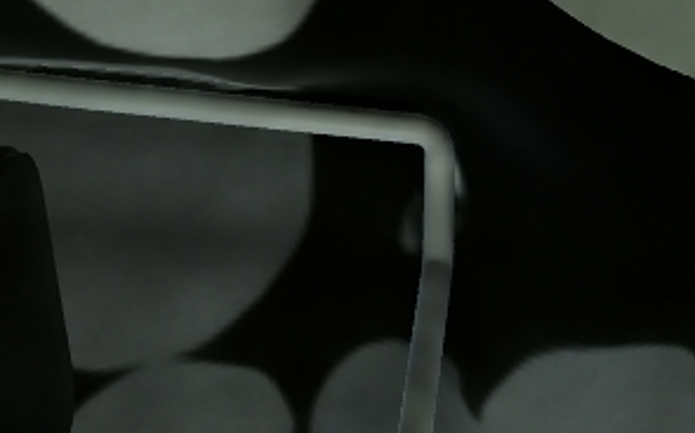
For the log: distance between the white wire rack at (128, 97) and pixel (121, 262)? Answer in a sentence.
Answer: distance from the white wire rack at (128, 97) to pixel (121, 262) is roughly 3.4 cm
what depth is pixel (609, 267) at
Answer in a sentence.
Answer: Pixel (609, 267) is at a depth of 26.6 cm.
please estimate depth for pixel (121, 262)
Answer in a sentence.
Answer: In camera coordinates, pixel (121, 262) has a depth of 29.9 cm.
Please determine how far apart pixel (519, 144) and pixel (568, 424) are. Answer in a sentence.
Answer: Pixel (519, 144) and pixel (568, 424) sit about 5.7 cm from each other.
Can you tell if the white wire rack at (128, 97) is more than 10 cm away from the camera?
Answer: Yes.
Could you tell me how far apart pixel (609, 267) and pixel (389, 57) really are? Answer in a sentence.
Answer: distance from pixel (609, 267) to pixel (389, 57) is roughly 5.5 cm
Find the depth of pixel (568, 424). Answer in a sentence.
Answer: From the lens, pixel (568, 424) is about 28.4 cm away.
